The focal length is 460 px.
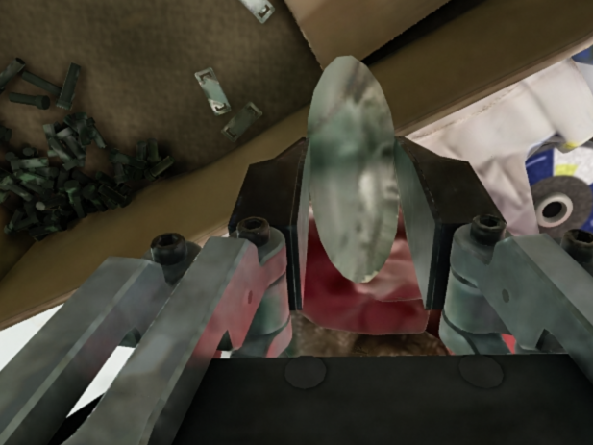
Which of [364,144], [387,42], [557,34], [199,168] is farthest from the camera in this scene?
[199,168]

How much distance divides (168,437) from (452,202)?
0.064 m

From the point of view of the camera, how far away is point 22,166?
291mm

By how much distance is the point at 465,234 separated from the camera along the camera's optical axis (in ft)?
0.242

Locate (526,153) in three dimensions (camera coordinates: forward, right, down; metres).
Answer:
(0.288, 0.149, -0.045)

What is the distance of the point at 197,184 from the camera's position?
28.6cm

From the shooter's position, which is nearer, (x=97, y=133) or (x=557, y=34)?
(x=557, y=34)

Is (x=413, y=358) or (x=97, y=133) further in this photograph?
(x=97, y=133)

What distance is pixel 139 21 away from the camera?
26.6 centimetres

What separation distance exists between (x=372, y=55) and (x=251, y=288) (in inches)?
9.43

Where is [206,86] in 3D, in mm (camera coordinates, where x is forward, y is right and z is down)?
(284, -56, -84)

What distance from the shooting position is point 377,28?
252 millimetres

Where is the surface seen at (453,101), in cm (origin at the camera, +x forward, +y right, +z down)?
(17.2, 6.0, -4.7)

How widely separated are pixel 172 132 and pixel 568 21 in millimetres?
228

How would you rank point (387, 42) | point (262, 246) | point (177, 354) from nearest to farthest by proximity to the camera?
point (177, 354) < point (262, 246) < point (387, 42)

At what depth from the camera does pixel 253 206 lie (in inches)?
3.44

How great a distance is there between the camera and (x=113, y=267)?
0.059m

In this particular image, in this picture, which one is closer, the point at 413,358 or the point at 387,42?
the point at 413,358

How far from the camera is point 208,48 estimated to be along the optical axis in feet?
0.894

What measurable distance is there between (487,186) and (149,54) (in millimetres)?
228

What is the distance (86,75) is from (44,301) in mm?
138

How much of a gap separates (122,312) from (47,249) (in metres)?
0.288

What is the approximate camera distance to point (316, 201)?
138 mm
